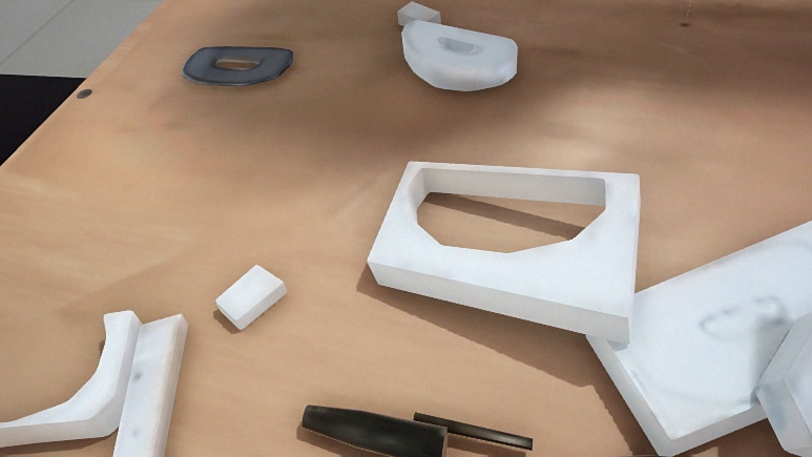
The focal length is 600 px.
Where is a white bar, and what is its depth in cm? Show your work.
Pixel: (148, 359)
Opposite edges: (128, 381), (175, 390)
Apparent span = sqrt((175 - 128)**2 + (390 - 381)**2) = 48 px
Actual span ~ 1.6 cm
Distance = focal length * actual span / apparent span = 600 * 1.6 / 48 = 20.0 cm
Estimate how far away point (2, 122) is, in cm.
110.9
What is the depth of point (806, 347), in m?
0.156
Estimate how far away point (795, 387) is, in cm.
15.1
